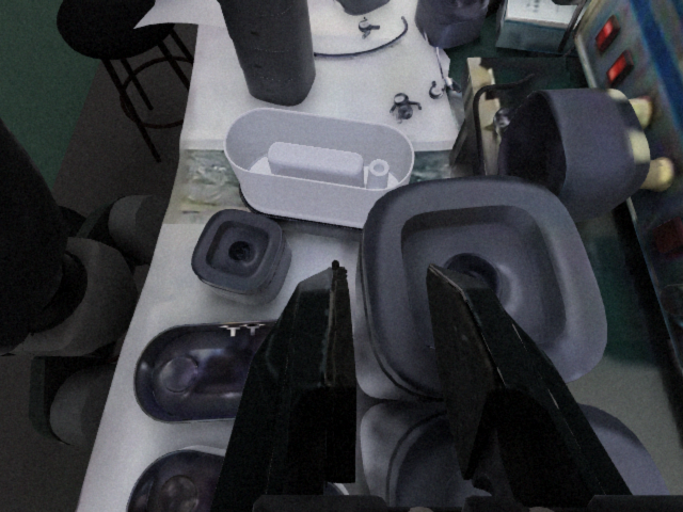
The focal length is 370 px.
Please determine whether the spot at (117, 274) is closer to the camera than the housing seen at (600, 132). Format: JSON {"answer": false}
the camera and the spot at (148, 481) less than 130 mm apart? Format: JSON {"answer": false}
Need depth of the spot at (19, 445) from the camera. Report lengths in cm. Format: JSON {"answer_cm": 102.2}
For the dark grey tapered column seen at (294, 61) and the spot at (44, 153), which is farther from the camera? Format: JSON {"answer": "spot at (44, 153)"}
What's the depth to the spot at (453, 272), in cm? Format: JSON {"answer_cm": 9.3}
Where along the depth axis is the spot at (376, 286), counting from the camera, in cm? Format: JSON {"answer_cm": 12.1}
